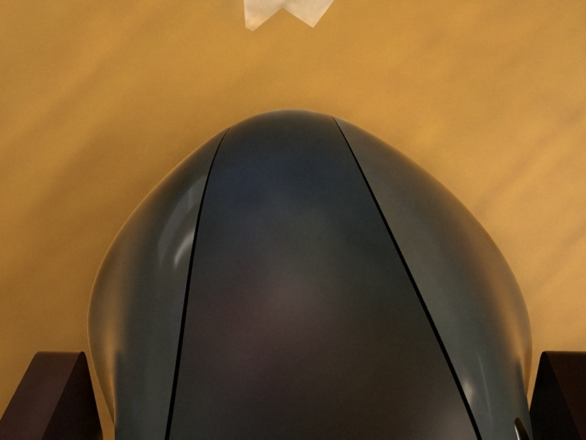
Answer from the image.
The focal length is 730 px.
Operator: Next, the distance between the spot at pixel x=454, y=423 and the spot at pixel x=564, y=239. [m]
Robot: 0.092 metres
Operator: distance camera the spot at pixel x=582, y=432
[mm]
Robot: 96 millimetres
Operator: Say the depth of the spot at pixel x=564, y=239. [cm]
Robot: 16.9 centimetres
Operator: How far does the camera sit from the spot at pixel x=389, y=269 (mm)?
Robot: 96 millimetres
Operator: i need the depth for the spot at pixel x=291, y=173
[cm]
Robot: 10.2 centimetres
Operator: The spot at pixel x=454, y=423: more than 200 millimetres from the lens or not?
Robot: nope
